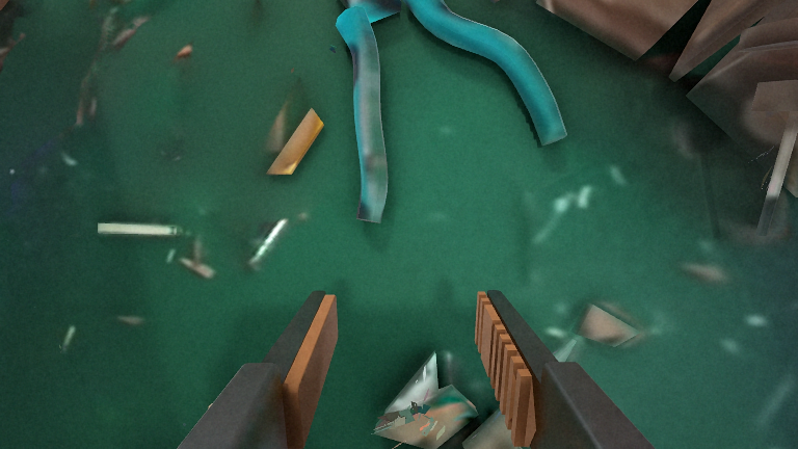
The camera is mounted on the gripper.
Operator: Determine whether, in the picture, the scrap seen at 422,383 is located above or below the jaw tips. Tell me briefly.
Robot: In the picture, the scrap seen at 422,383 is below the jaw tips.
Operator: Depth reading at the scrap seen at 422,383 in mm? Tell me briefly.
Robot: Roughly 156 mm.
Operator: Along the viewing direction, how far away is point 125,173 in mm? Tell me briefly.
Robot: About 173 mm from the camera.
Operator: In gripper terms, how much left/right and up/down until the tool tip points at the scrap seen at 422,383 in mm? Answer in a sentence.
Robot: Shift it 9 mm right and 58 mm down.
